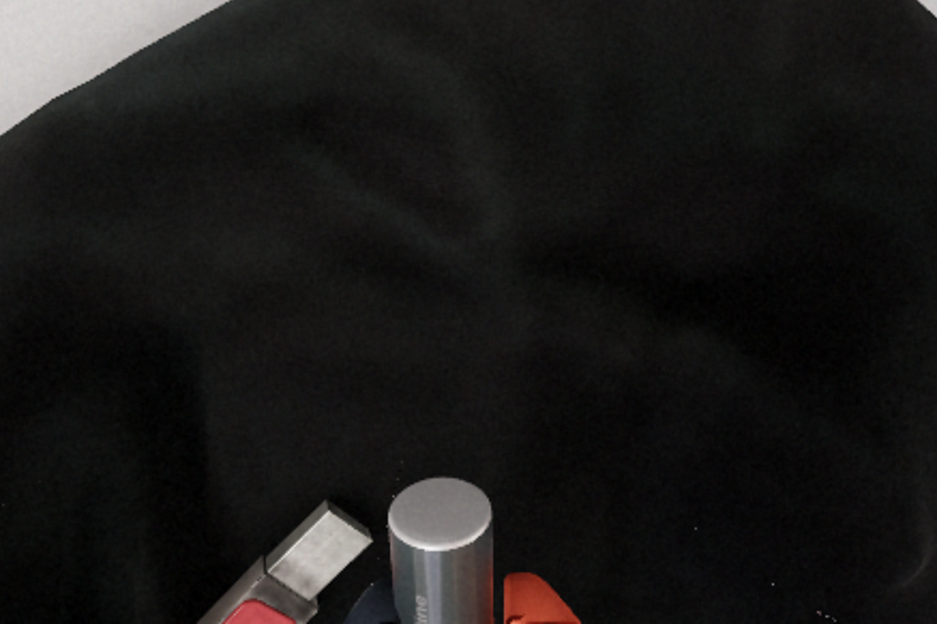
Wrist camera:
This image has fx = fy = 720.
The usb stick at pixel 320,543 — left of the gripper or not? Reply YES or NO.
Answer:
YES
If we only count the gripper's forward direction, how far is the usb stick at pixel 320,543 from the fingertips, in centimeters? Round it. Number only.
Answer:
2
